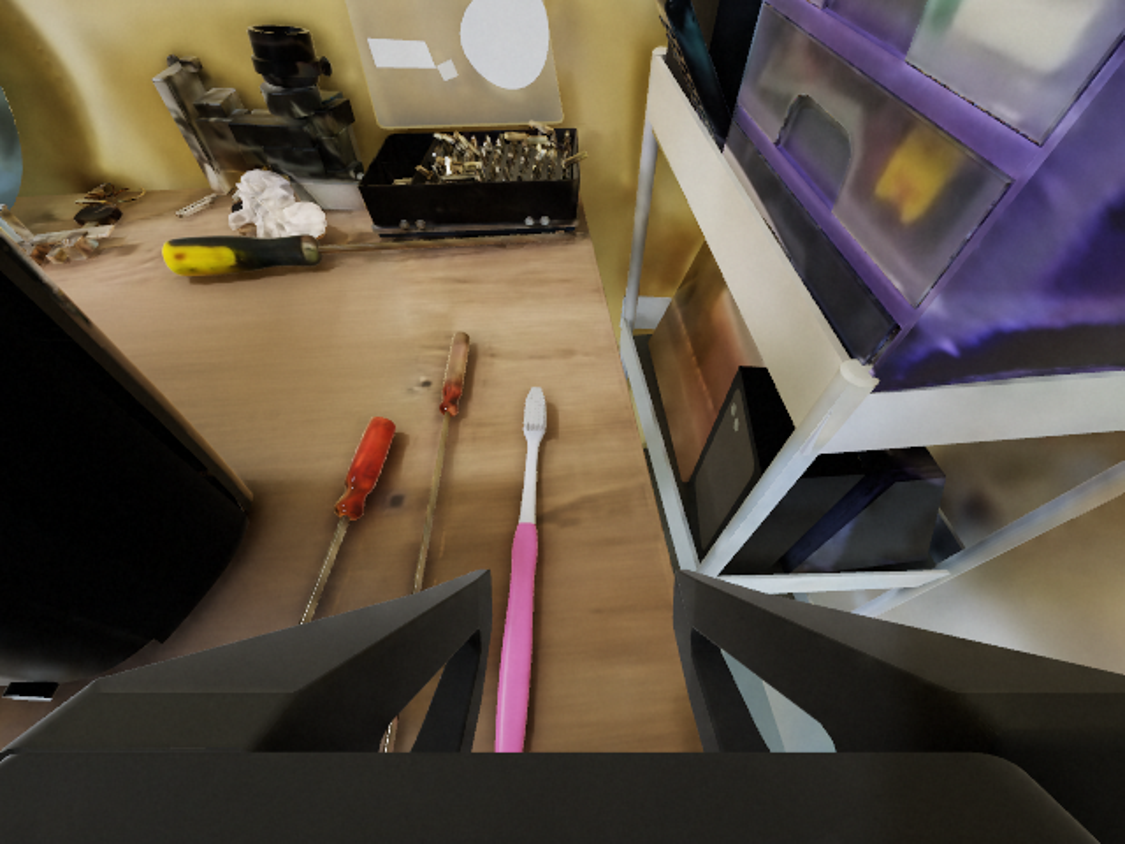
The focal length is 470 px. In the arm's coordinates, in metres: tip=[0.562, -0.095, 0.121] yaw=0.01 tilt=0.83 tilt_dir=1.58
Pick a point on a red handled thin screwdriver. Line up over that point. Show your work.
Red handled thin screwdriver: at (368, 468)
Where the gripper would land: (573, 671)
Offset right in the picture ≈ -0.102 m
Offset up in the picture ≈ 0.090 m
Picture right, in the arm's axes = (cos(yaw), sin(yaw)) = (cos(0.01), sin(0.01)) = (1.000, 0.010)
Picture up, in the arm's axes = (-sin(yaw), cos(yaw)) = (-0.010, 1.000)
Move = offset right * picture right + offset up * picture up = -0.102 * (1.000, 0.010) + 0.090 * (-0.010, 1.000) = (-0.103, 0.089) m
New position = tip + move = (0.562, -0.095) + (-0.103, 0.089) = (0.459, -0.006) m
Length of the move = sqrt((-0.103)^2 + 0.089^2) = 0.136 m
Lined up before moving (within 0.02 m)? 0.136 >= 0.02, so no
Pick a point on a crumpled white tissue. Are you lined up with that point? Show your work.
Crumpled white tissue: at (261, 194)
Where the gripper would land: (573, 671)
Offset right in the picture ≈ -0.241 m
Offset up in the picture ≈ 0.331 m
Picture right, in the arm's axes = (cos(yaw), sin(yaw)) = (cos(0.01), sin(0.01)) = (1.000, 0.010)
Picture up, in the arm's axes = (-sin(yaw), cos(yaw)) = (-0.010, 1.000)
Move = offset right * picture right + offset up * picture up = -0.241 * (1.000, 0.010) + 0.331 * (-0.010, 1.000) = (-0.244, 0.329) m
New position = tip + move = (0.562, -0.095) + (-0.244, 0.329) = (0.318, 0.234) m
Length of the move = sqrt((-0.244)^2 + 0.329^2) = 0.410 m
Lined up (within 0.02 m)? 0.410 >= 0.02, so no
